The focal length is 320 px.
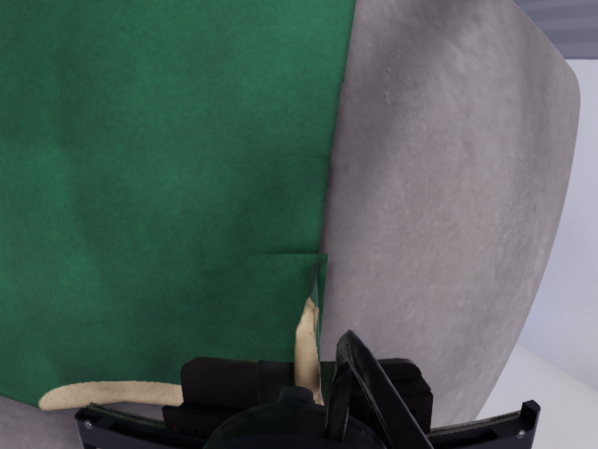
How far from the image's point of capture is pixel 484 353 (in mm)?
417

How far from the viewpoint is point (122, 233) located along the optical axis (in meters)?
0.183

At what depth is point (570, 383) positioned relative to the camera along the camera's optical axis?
739mm

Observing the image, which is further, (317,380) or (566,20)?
(566,20)

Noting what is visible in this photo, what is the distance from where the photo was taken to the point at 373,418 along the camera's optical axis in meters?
0.087

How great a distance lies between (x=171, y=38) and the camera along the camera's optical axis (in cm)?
16.2

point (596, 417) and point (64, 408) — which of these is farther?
point (596, 417)

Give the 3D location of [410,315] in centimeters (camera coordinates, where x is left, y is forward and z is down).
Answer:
(-11.6, 31.2, 9.6)

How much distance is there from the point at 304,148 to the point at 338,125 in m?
0.033

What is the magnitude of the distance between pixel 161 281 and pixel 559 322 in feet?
4.260

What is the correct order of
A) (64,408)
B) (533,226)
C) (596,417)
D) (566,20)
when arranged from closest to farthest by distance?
1. (64,408)
2. (533,226)
3. (596,417)
4. (566,20)

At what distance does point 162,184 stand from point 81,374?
16.6 cm

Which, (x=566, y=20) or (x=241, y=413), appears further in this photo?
(x=566, y=20)

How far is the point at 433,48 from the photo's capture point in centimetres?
23.5

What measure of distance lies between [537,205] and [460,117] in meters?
0.225

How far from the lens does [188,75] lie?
17.3cm

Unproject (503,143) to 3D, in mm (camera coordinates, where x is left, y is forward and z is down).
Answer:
(-228, 302, -90)

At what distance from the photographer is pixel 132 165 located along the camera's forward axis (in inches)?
6.90

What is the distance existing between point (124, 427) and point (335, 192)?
0.201m

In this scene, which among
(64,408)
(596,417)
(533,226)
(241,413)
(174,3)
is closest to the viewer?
(241,413)

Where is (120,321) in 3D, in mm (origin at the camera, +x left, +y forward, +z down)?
(127, 196, 68)

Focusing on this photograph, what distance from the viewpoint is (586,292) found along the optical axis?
79.5 centimetres
